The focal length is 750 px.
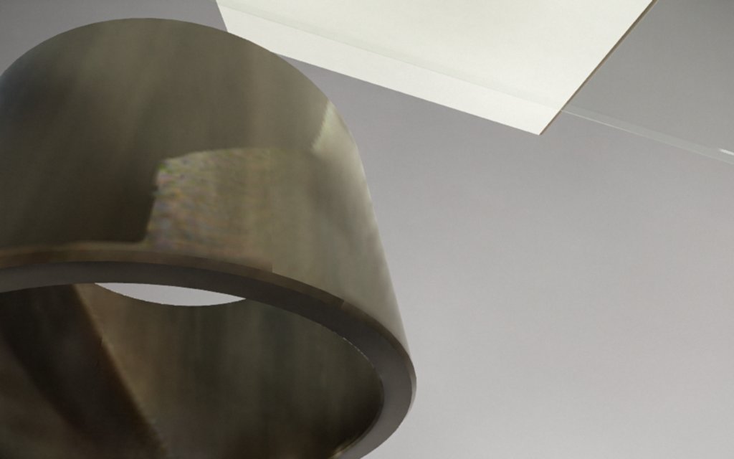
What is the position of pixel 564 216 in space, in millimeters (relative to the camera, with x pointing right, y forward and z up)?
(516, 1952, 35)

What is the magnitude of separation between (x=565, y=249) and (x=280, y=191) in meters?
1.900

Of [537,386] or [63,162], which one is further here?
[537,386]

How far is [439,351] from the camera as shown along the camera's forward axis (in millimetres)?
1888

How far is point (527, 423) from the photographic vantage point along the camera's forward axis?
1.862 m

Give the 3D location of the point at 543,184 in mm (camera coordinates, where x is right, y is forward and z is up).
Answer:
(465, 1965, 118)

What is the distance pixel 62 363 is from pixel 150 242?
0.088 meters

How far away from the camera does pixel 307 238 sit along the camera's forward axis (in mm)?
109

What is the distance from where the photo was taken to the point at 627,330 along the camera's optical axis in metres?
1.906

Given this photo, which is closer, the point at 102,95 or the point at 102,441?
the point at 102,95

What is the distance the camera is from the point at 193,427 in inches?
6.63

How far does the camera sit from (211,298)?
1898 mm

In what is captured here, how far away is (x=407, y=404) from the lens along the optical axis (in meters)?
0.132

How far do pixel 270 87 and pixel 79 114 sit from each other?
0.034m

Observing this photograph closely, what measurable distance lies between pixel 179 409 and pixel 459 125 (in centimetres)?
186.6

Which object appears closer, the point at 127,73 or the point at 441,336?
the point at 127,73

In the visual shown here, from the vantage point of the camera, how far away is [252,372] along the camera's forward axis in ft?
0.573

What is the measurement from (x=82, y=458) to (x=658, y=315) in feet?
6.365

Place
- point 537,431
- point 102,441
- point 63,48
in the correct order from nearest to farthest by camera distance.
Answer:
point 63,48 < point 102,441 < point 537,431

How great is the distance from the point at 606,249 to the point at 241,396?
74.18 inches

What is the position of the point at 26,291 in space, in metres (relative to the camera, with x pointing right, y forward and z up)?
(-0.076, 0.167, -0.014)

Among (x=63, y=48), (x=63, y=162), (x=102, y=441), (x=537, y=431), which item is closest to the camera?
(x=63, y=162)

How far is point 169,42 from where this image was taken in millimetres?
134
